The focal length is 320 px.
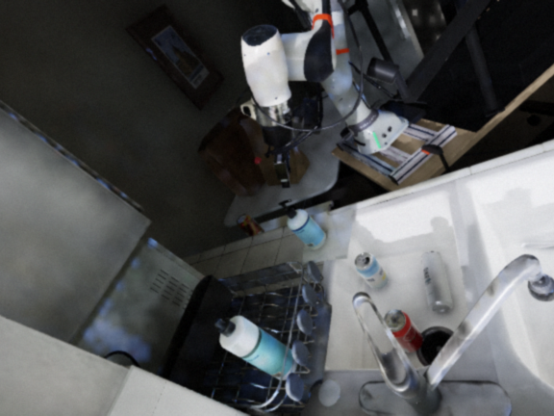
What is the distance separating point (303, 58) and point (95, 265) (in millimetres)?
646

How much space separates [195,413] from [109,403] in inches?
5.27

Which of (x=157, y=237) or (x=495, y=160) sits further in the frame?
(x=157, y=237)

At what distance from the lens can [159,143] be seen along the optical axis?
5.844ft

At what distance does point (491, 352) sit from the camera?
1.627ft

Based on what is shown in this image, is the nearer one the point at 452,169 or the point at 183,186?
the point at 183,186

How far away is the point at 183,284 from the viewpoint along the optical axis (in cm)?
101.1

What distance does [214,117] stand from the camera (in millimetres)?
2180

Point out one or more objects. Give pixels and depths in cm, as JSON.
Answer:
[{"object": "dish rack", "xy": [268, 275], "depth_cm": 86.0}]

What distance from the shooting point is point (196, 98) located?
2.10 metres

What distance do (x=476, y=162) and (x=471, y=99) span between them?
961 millimetres

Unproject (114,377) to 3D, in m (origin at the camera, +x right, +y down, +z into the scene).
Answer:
(-0.216, 0.229, 0.448)

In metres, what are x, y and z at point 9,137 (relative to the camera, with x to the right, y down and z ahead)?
(-0.546, -0.146, 0.702)

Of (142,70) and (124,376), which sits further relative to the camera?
(142,70)

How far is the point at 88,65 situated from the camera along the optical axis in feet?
5.25

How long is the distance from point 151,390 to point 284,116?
0.54 metres

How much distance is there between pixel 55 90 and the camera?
4.759ft

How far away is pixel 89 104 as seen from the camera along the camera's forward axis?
154.9 cm
